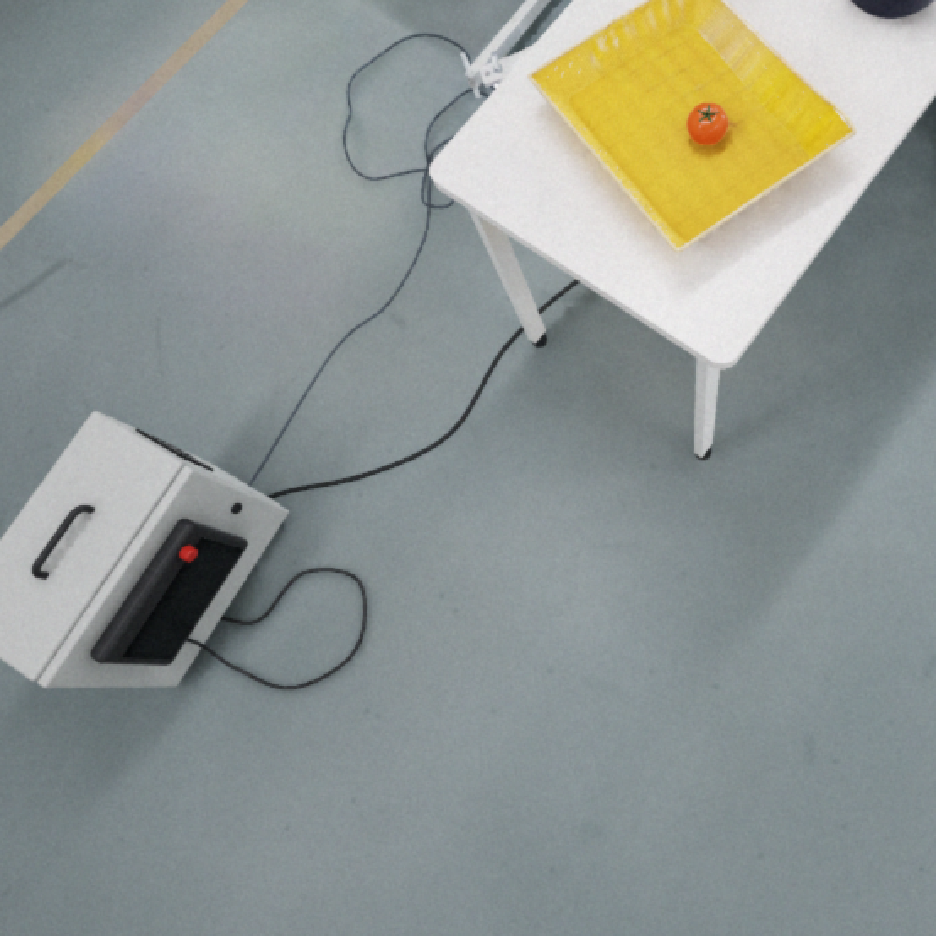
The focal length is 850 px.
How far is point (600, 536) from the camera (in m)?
1.94
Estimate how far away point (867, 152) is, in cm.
131.8
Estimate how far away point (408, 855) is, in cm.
178.7
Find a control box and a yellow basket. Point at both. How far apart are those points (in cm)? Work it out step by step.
Control box: at (169, 527), depth ≈ 163.1 cm
Yellow basket: at (649, 125), depth ≈ 135.8 cm
Difference in the image plane ≈ 112.9 cm
Depth difference = 163.1 - 135.8 = 27.3 cm
Straight-line distance = √(difference in the image plane² + depth difference²) = √(112.9² + 27.3²) = 116.2 cm
